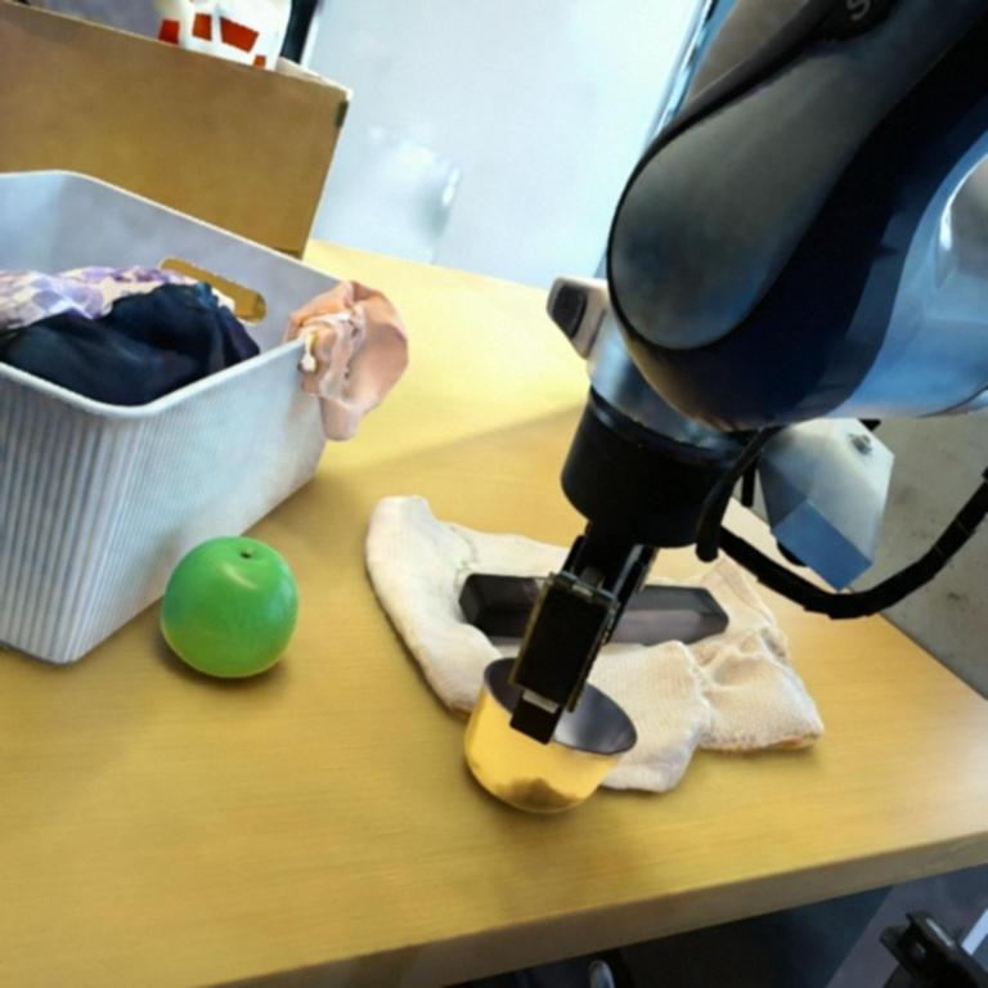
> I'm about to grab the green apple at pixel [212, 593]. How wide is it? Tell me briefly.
I'd put it at 0.075 m.
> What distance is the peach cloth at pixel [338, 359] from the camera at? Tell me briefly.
Looks like 0.742 m.
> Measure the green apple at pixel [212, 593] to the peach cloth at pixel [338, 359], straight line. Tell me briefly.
I'd say 0.219 m.
